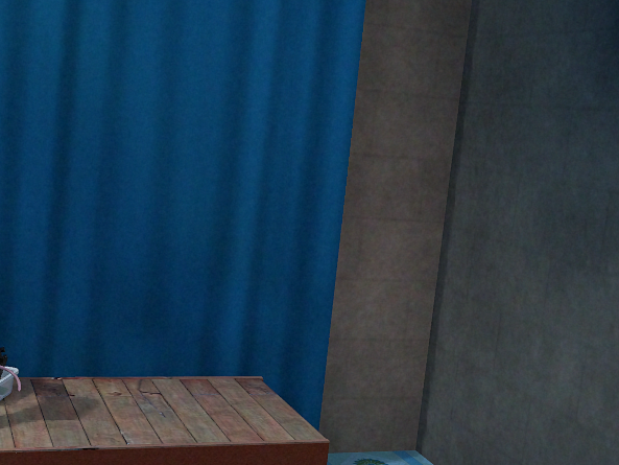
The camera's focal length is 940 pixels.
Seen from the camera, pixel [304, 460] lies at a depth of 227 centimetres.
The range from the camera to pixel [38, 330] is 253 centimetres.
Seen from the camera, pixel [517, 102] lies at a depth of 278 centimetres.
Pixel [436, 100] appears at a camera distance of 306 centimetres.
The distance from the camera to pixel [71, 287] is 256 centimetres.
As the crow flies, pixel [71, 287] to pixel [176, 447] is 64 centimetres.
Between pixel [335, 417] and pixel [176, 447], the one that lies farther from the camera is pixel [335, 417].
